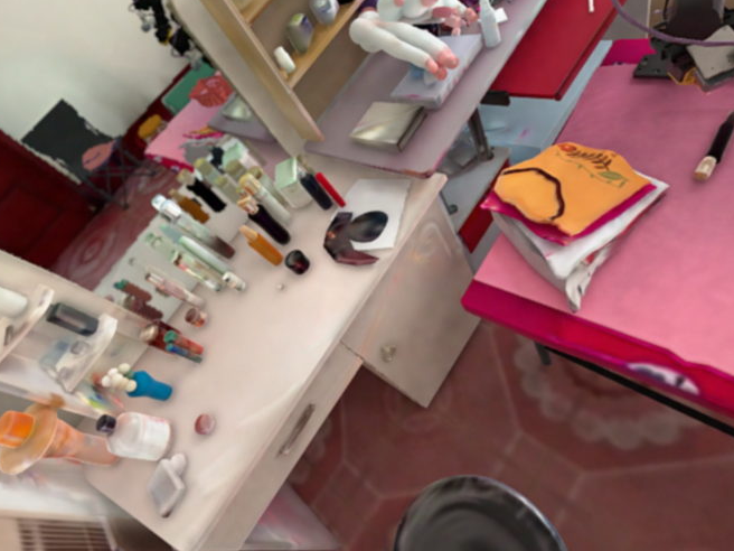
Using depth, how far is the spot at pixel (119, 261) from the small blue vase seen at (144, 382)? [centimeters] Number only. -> 28.5
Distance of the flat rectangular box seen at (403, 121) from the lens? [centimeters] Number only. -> 90.7
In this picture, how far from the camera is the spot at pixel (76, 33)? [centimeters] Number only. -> 72.3
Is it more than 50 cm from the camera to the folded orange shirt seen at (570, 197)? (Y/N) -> Y.
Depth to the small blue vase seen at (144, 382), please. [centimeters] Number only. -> 86.8
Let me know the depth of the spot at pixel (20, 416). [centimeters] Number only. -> 76.0
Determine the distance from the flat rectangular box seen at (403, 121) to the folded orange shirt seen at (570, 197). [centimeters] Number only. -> 37.7
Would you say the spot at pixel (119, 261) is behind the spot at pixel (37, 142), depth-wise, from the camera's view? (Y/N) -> Y.
